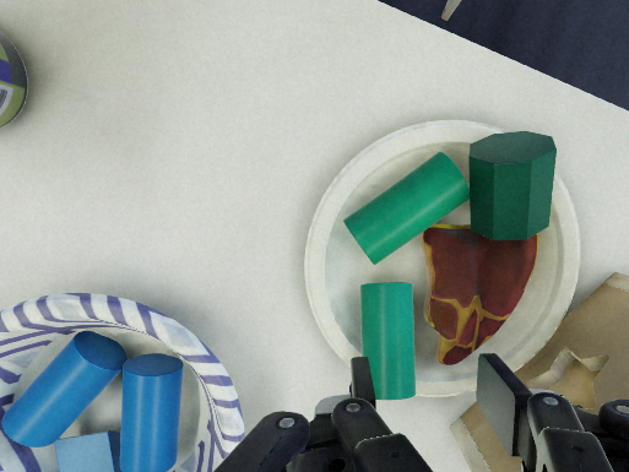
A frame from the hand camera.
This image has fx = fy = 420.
Input: Find the gripper displacement, left-right and up-down in the camera view, that aligns it with the toy steak at <491, 292>. (in inches)
Output: right 2.1, up 0.6
Input: Before grasping the blue block at <80, 464>, what lateral and vertical alignment move is needed (inches)?
Output: left 7.0, down 3.0
Input: I need to point straight at the green cylinder at <386, 310>. How much left/right, how much up/down (inches)?
Output: left 0.3, up 0.4
Input: With respect to the gripper, is the dark green block at <520, 164> located on the left or on the right?
Output: right
Input: How far is it from the fingertips to the blue cylinder at <140, 455> (inches)?
Output: 6.3
Input: Tool tip moves 0.9 inches along its heading. Still short of the blue block at <80, 464> afterwards?
Output: yes
